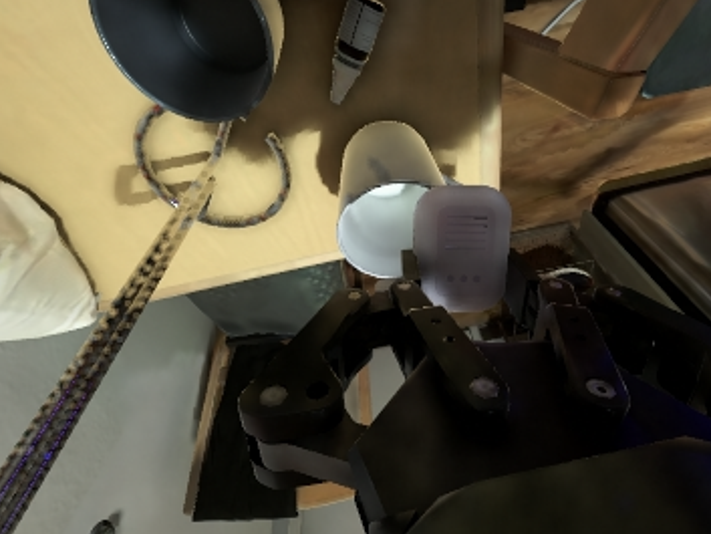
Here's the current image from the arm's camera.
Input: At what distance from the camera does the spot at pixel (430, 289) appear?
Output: 0.152 m
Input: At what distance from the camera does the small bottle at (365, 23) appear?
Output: 0.231 m
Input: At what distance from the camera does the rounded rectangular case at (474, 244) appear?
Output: 0.146 m
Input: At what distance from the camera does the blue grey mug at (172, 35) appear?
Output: 0.245 m
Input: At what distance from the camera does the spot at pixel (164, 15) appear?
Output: 0.238 m
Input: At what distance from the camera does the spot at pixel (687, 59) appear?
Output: 0.290 m
